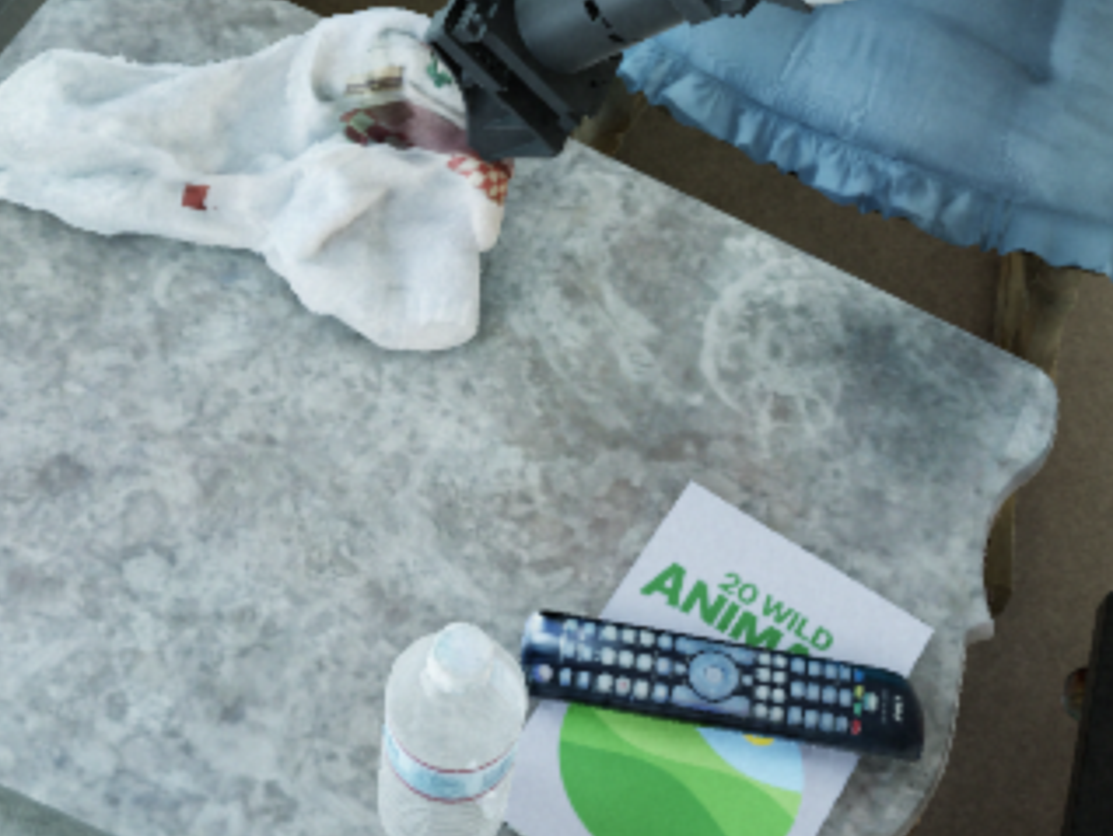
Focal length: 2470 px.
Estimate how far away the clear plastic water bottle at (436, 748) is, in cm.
112.4
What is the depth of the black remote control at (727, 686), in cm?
128.1
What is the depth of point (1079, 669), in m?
1.91
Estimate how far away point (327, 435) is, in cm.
134.9
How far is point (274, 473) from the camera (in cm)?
133.0
